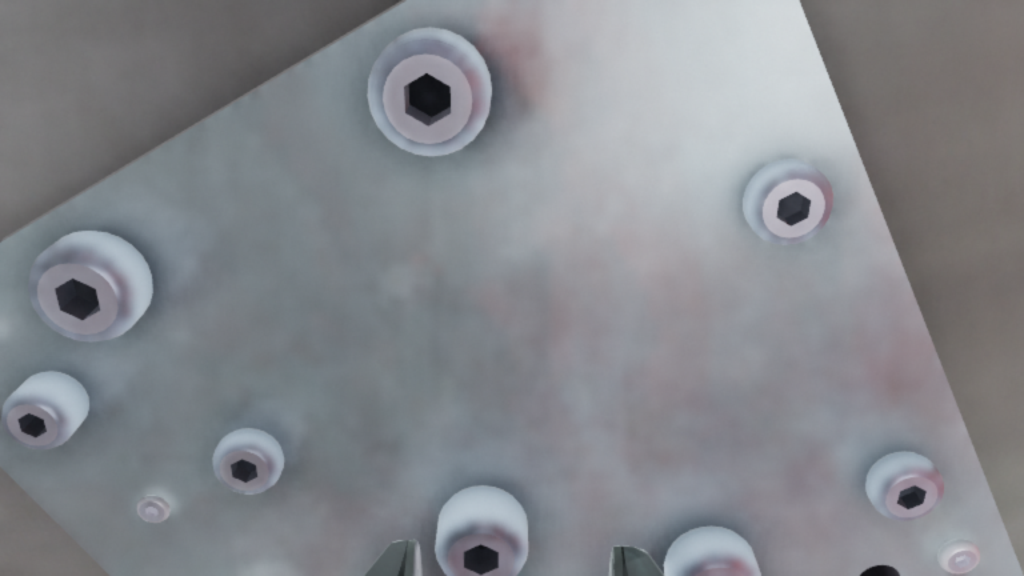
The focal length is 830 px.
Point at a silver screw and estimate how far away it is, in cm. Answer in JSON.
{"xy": [490, 530], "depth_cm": 10.3}
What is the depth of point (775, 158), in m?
0.09
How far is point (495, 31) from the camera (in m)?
0.09
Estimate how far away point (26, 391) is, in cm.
9.8
